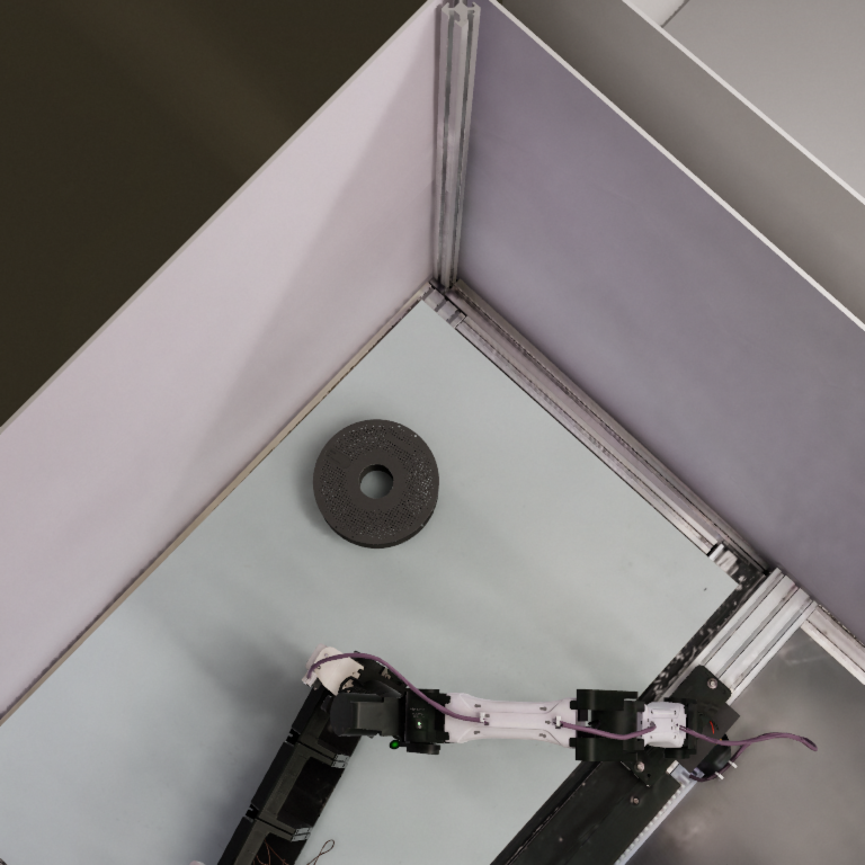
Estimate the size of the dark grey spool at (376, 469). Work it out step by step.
Real size ≈ 21.2 cm
Opposite edges: (376, 418), (376, 548)
Size in pixels = 548 − 418 = 130 px
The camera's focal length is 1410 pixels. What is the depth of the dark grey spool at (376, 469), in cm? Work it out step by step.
Distance from the camera = focal length × real size ÷ size in pixels = 1410 × 21.2 ÷ 130 = 229.9 cm
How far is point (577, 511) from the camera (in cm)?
230.9
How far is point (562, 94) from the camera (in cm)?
150.3
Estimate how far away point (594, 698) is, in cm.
182.2
